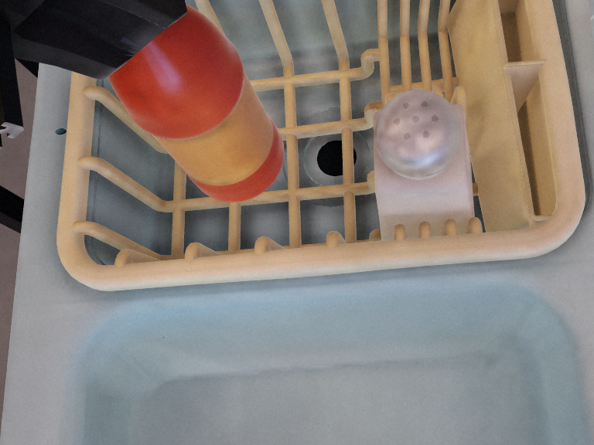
Determine the distance from the point at (141, 89) to the red bottle at (175, 85).

The 3D distance between the point at (141, 89) and the red bottle at (175, 85) comes to 8 millimeters.

whether the point at (96, 404) is farther from the viewer than the red bottle at (175, 85)

yes

Which lies at the greater depth: the point at (437, 412) or the yellow dish rack at (517, 202)?

Of the point at (437, 412) and the yellow dish rack at (517, 202), the more remote from the camera is the point at (437, 412).

What's the camera's distance to the point at (369, 200)?

Relative to the camera, the point at (369, 200) sits at a depth of 317 millimeters.

Work out how far the yellow dish rack at (517, 202) is from the point at (184, 324).

Between the yellow dish rack at (517, 202) and the point at (184, 324), the distance is 127 millimeters.

The point at (369, 200) from the point at (96, 404), distance?

Measured point to point, the point at (369, 200) and the point at (96, 404) are 136 millimeters apart.

From where this photo was taken, how far away is the point at (170, 419)?

From the lens, the point at (170, 419) is about 309 millimeters away.

depth from camera for the point at (141, 89)

The point at (141, 89) is at a depth of 181 millimeters.

